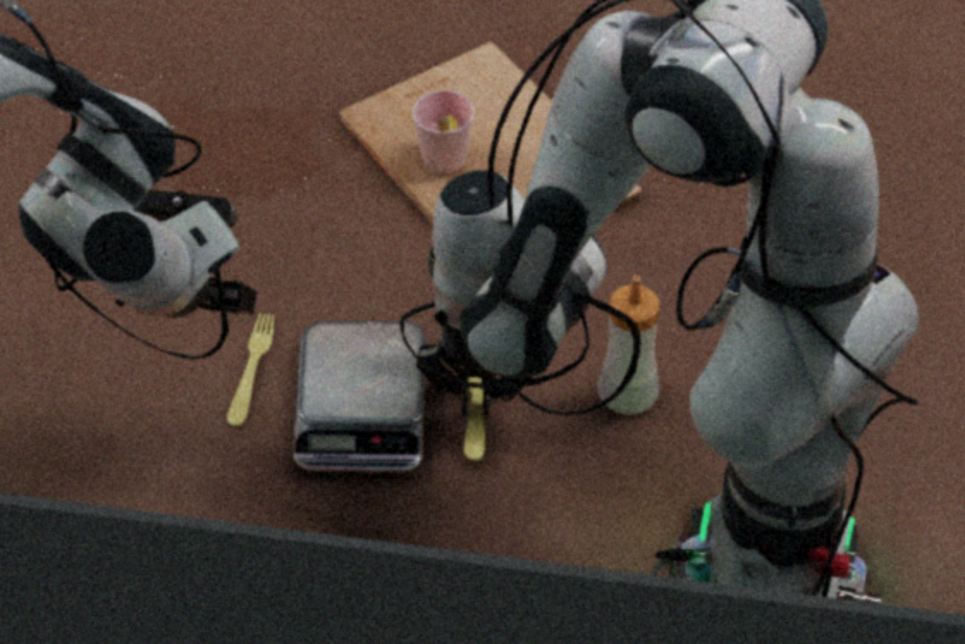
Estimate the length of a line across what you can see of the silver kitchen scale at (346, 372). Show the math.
Actual size ≈ 14.6 cm
Opposite edges: (296, 395), (424, 398)
Size in the image = √((424 − 296)² + (398 − 395)²) = 128 px
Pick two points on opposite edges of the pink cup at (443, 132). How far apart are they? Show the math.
Actual size ≈ 10.2 cm
Opposite edges: (443, 91), (443, 172)
Size in the image = 172 − 91 = 81 px
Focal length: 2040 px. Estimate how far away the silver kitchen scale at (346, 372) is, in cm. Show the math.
Distance = focal length × actual size ÷ size in the image = 2040 × 14.6 ÷ 128 = 232.7 cm
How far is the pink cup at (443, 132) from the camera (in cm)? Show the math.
Distance = focal length × actual size ÷ size in the image = 2040 × 10.2 ÷ 81 = 256.9 cm
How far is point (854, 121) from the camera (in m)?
1.719
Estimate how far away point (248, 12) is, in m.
2.867
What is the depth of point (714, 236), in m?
2.490
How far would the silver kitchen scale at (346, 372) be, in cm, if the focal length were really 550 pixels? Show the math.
Distance = focal length × actual size ÷ size in the image = 550 × 14.6 ÷ 128 = 62.7 cm
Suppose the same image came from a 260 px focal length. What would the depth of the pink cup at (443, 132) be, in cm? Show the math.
Distance = focal length × actual size ÷ size in the image = 260 × 10.2 ÷ 81 = 32.7 cm
